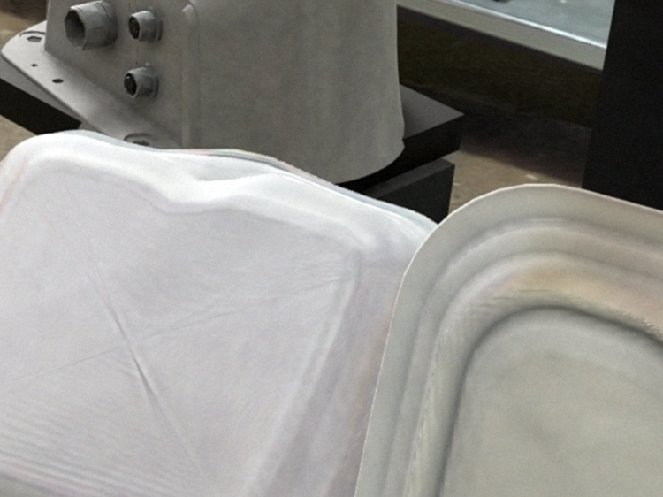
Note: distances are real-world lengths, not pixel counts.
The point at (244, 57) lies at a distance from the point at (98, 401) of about 14.1 inches.
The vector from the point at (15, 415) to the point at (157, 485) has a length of 2.2 inches.
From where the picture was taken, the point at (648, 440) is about 21.5 inches away.
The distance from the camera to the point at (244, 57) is 39.2 inches.
